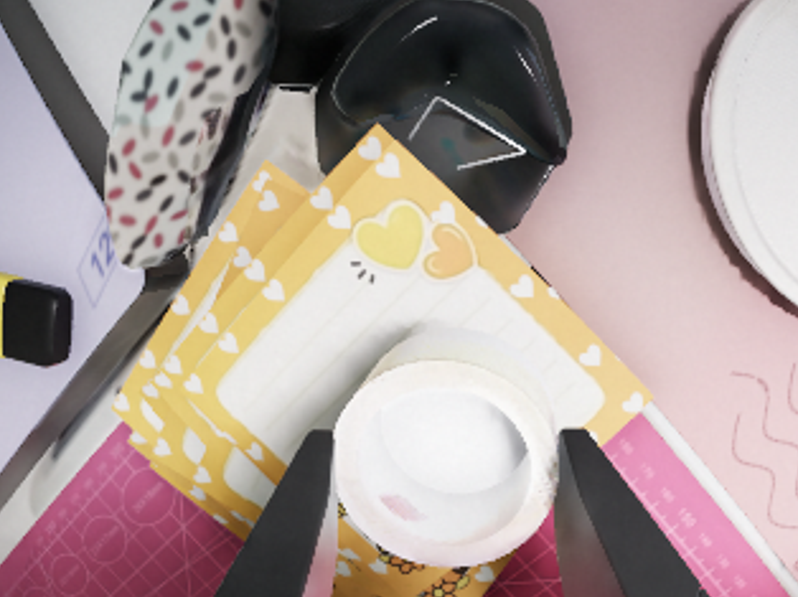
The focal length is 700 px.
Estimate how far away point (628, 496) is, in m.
0.093
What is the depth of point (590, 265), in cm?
18.5
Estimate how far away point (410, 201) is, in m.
0.168
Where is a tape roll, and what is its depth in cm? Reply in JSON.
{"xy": [468, 415], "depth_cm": 11.9}
